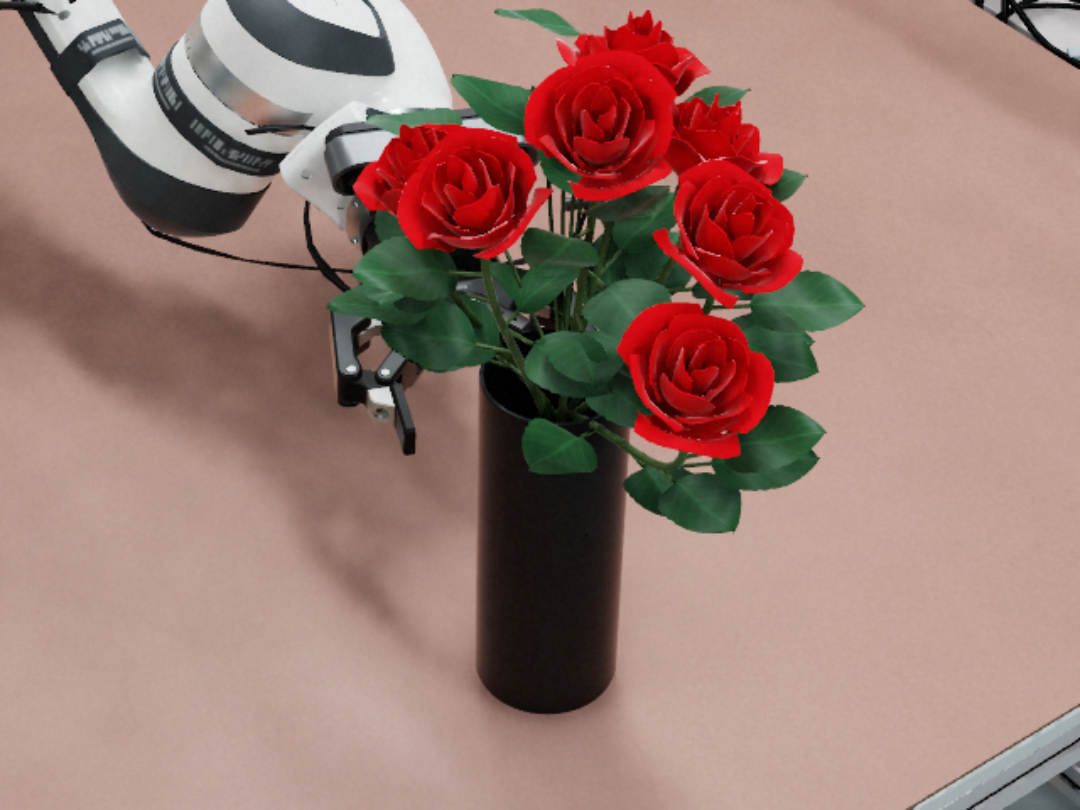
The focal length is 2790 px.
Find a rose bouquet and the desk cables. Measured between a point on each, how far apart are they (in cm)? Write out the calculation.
Rose bouquet: pixel (613, 118), depth ≈ 124.3 cm
Desk cables: pixel (1006, 7), depth ≈ 207.9 cm
Gap in the image plane ≈ 35.8 cm
Depth gap = 207.9 - 124.3 = 83.6 cm
Total distance = √(gap in the image plane² + depth gap²) = √(35.8² + 83.6²) = 90.9 cm
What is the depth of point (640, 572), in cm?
161.7
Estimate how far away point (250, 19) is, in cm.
162.6
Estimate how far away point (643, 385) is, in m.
1.244
